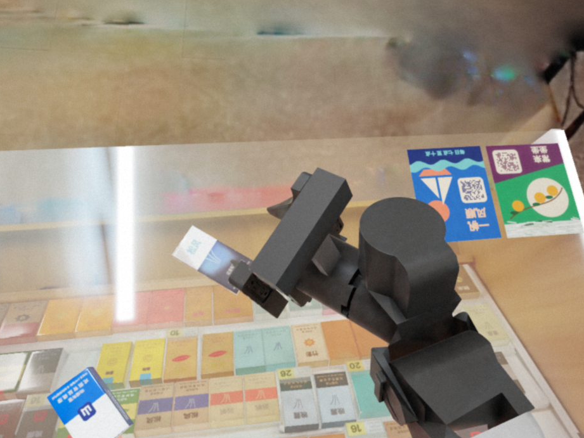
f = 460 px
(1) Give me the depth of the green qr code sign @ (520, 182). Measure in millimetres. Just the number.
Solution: 690
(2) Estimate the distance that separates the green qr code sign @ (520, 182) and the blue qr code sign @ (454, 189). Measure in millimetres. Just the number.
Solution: 105
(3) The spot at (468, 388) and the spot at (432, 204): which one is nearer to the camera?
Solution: spot at (468, 388)
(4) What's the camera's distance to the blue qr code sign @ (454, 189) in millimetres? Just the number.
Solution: 675
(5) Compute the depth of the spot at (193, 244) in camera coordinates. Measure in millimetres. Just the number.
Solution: 601
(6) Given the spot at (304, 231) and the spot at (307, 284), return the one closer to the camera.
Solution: spot at (304, 231)
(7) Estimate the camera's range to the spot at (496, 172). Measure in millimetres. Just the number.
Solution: 691
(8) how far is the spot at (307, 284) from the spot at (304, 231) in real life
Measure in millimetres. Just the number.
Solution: 84
